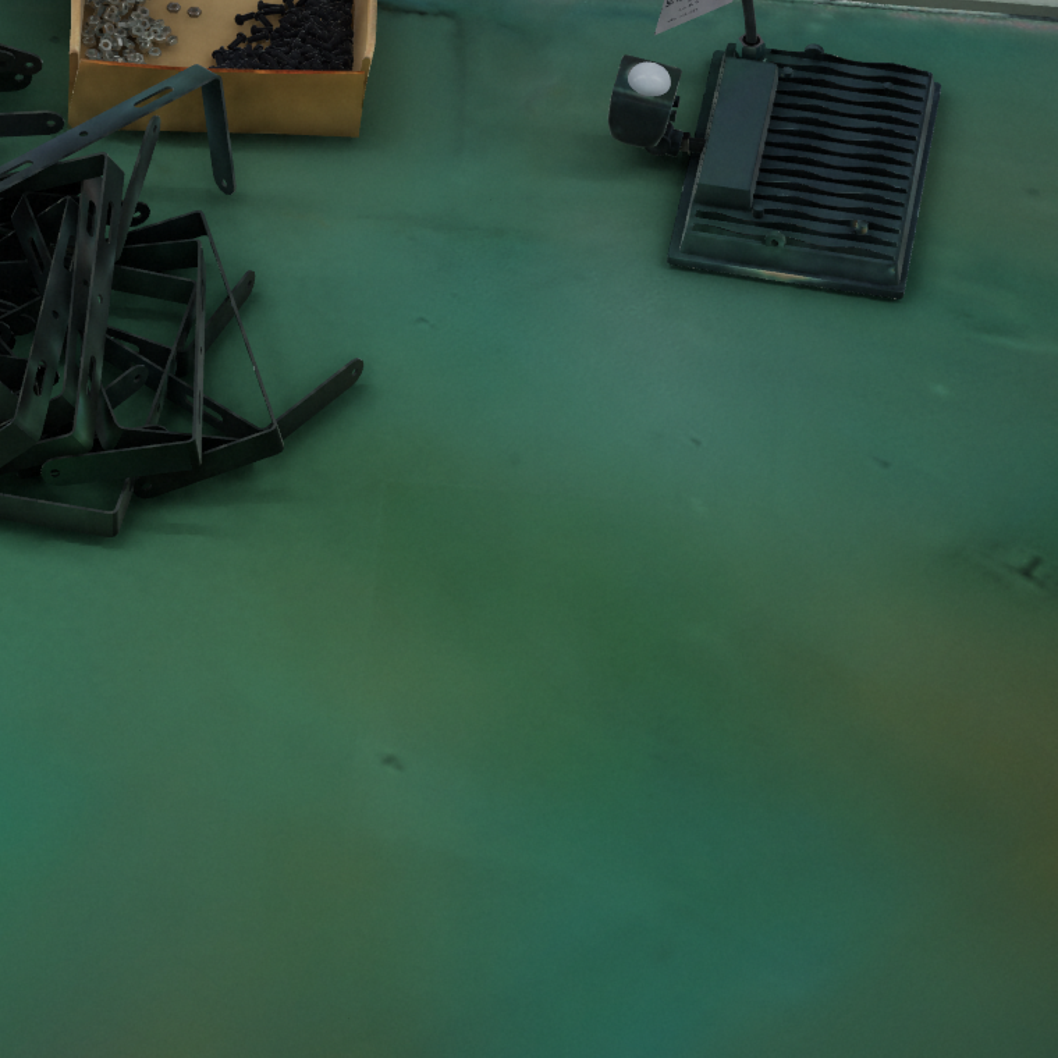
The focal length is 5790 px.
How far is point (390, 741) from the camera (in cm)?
284.3
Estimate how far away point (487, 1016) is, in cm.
271.5
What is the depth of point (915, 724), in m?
2.864
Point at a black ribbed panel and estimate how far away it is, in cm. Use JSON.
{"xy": [803, 196], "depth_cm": 312.2}
